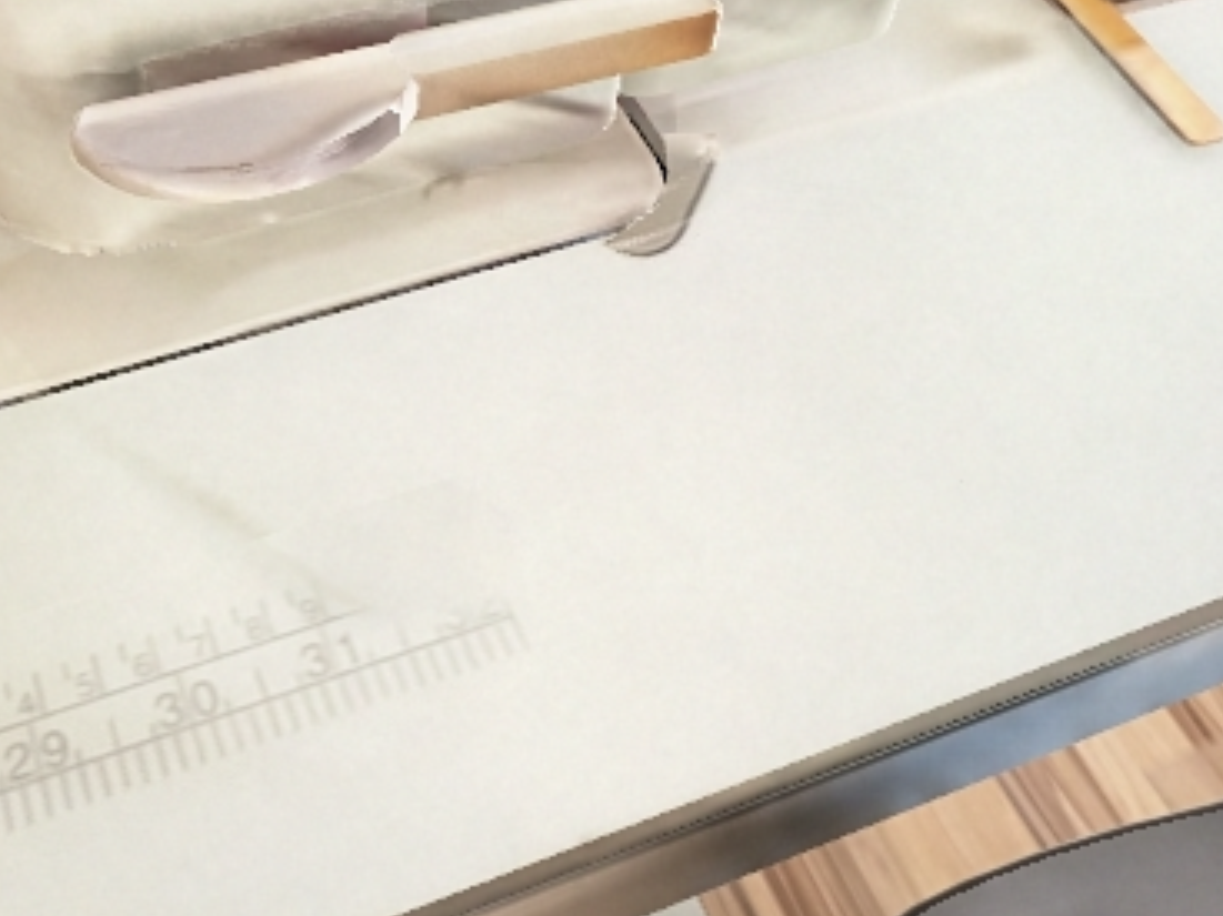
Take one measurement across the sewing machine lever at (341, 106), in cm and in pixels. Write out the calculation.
True size ≈ 12.7 cm
Edge pixels: (90, 175), (719, 5)
Apparent size = √((719 - 90)² + (175 - 5)²) = 652 px
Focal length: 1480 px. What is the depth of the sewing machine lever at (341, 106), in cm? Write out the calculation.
Distance from the camera = focal length × true size / apparent size = 1480 × 12.7 / 652 = 28.8 cm
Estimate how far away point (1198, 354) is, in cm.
30.0
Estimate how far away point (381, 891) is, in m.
0.23
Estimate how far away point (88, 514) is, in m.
0.27
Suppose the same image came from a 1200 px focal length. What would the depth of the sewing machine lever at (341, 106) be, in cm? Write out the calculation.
Distance from the camera = focal length × true size / apparent size = 1200 × 12.7 / 652 = 23.4 cm
